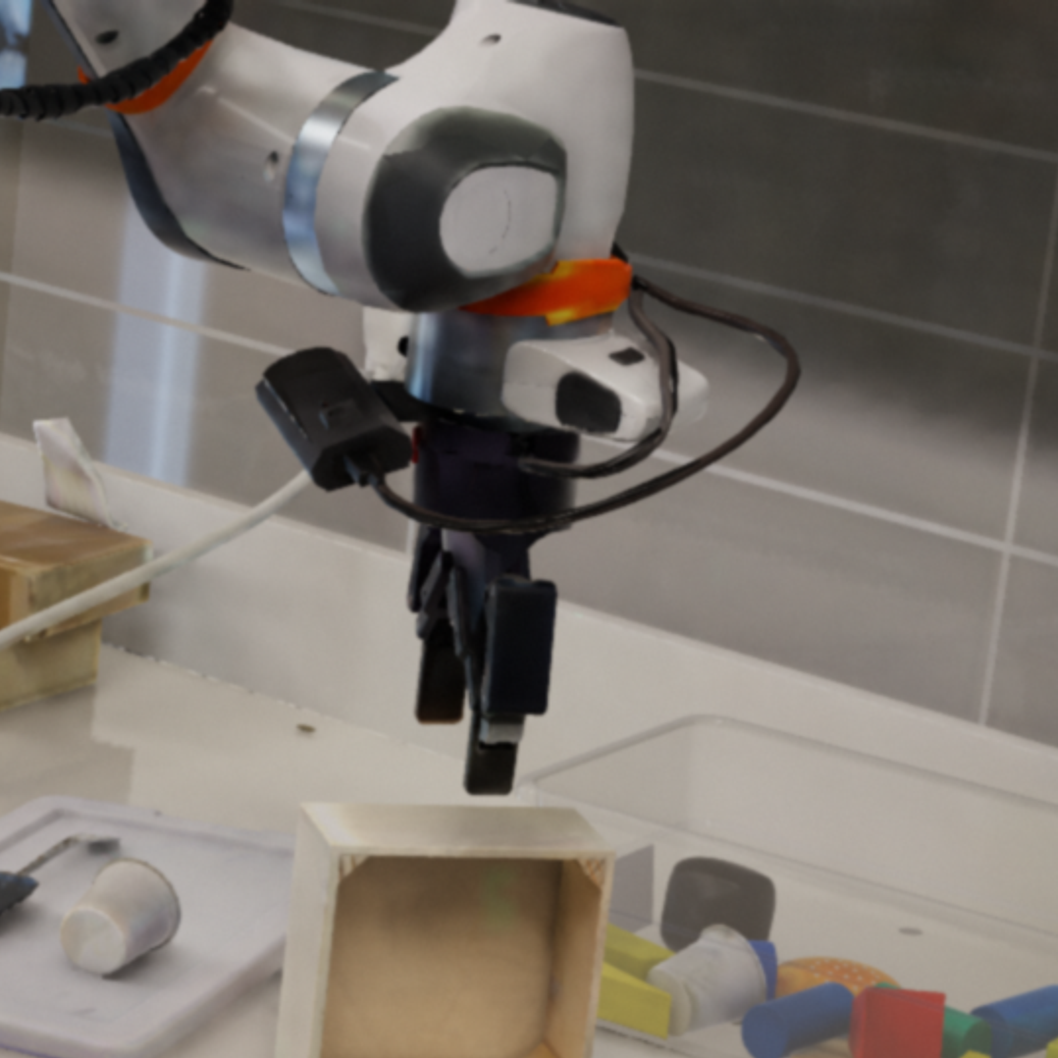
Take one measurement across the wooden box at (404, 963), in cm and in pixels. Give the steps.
Physical size ≈ 14.4 cm
Edges: (284, 961), (602, 968)
Apparent size = √((602 − 284)² + (968 − 961)²) = 318 px
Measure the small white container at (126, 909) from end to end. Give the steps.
Physical size ≈ 6.0 cm
Edges: (60, 942), (171, 885)
Apparent size = √((171 − 60)² + (942 − 885)²) = 125 px
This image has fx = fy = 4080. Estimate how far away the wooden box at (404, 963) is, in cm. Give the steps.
Depth = focal length × physical size / apparent size = 4080 × 14.4 / 318 = 184.8 cm
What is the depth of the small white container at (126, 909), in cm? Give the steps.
Depth = focal length × physical size / apparent size = 4080 × 6.0 / 125 = 195.8 cm
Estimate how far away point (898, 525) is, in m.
2.217
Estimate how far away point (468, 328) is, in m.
1.738
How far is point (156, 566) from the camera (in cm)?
227.9
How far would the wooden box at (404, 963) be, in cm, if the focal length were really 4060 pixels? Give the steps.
Depth = focal length × physical size / apparent size = 4060 × 14.4 / 318 = 183.8 cm
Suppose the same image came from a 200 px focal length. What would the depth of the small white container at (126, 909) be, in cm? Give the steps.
Depth = focal length × physical size / apparent size = 200 × 6.0 / 125 = 9.6 cm
